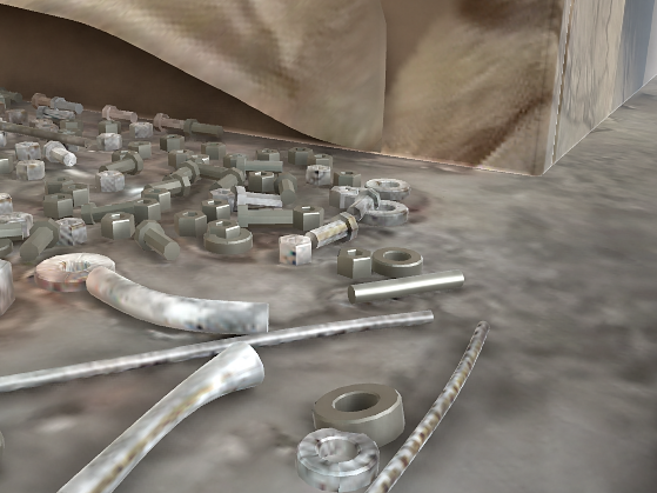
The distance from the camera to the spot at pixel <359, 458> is 11.4 centimeters.
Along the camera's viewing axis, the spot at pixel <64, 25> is 34.1 centimeters out.
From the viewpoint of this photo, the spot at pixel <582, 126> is 31.8 centimeters away.
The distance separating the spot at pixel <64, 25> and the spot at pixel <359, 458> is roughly 28.3 centimeters.
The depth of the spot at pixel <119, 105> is 34.2 centimeters.
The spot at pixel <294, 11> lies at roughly 27.8 centimeters from the camera.
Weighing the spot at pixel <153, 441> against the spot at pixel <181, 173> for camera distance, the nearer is the spot at pixel <153, 441>.
